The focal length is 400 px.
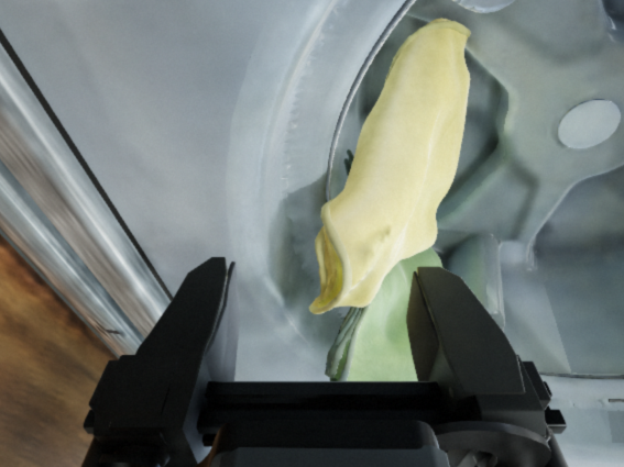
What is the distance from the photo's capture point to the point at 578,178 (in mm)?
212

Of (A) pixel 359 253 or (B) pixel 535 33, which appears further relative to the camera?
(B) pixel 535 33

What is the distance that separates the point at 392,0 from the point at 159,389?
105 millimetres

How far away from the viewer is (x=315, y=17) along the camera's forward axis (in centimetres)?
8.4

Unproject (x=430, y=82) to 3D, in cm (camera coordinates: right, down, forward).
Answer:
(4.4, -5.5, 14.7)

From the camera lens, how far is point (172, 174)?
117mm

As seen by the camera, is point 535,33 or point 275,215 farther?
point 535,33

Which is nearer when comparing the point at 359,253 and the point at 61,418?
the point at 359,253

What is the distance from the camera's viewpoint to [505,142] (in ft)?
0.682

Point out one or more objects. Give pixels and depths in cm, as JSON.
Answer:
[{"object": "yellow cloth", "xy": [417, 115], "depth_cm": 14.2}]

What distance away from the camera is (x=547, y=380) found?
0.216 metres

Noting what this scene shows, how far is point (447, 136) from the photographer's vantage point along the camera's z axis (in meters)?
0.168

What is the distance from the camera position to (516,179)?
0.219 m

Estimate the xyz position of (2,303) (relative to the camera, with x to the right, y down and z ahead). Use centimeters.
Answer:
(-10.4, 2.4, 13.7)

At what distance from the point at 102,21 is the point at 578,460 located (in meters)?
0.274

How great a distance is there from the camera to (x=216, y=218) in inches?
5.00

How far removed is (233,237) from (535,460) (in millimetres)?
97

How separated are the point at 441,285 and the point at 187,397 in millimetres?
67
